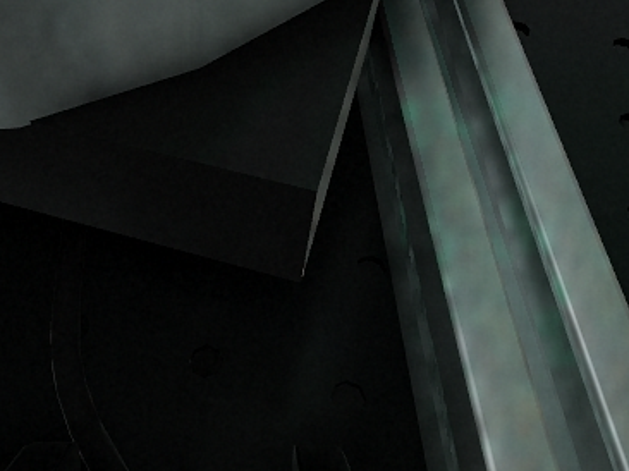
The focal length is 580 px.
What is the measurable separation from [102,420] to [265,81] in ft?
0.203

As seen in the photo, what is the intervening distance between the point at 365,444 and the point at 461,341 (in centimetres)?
2.9

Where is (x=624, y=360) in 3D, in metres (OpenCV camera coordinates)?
(0.040, 0.016, 0.080)

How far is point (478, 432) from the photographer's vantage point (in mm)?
74

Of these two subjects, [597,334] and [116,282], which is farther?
[116,282]

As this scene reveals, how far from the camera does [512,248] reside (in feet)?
0.316

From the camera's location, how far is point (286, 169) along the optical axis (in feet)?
0.228

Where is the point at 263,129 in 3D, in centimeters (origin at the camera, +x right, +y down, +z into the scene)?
(-0.7, -1.3, 7.2)

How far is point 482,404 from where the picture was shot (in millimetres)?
75

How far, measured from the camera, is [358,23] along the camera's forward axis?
0.084 meters

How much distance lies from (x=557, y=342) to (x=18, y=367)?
0.287ft

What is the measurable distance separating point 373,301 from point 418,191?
0.026 meters

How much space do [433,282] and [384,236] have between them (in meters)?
0.030

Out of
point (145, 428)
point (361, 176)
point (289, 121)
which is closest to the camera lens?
point (289, 121)

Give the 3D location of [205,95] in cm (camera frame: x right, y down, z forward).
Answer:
(-1.4, -1.8, 7.4)

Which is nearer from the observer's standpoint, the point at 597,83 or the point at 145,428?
the point at 145,428

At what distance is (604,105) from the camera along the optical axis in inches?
5.52

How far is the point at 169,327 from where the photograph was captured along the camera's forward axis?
0.103 metres

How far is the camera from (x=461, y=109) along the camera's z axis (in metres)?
0.111

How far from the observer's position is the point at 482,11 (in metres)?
0.114

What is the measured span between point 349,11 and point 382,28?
27 millimetres

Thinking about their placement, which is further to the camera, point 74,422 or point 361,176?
point 361,176

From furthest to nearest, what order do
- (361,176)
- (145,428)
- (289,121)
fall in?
(361,176) > (145,428) > (289,121)
